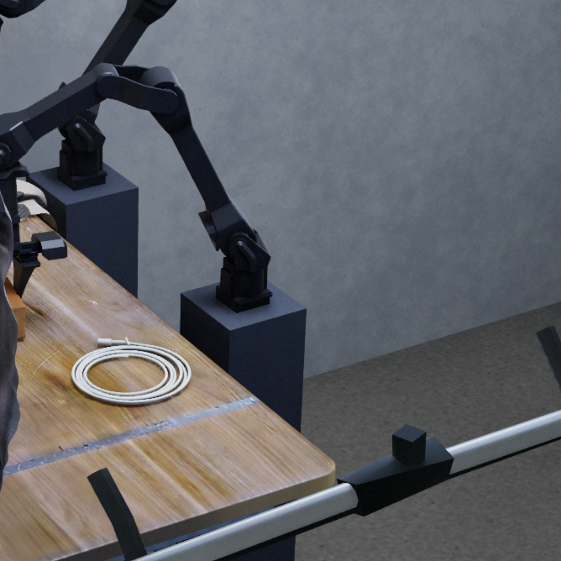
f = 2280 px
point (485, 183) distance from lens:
5.13 meters
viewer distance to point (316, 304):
4.98 meters
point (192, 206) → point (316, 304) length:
0.44 meters
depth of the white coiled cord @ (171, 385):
3.26 meters
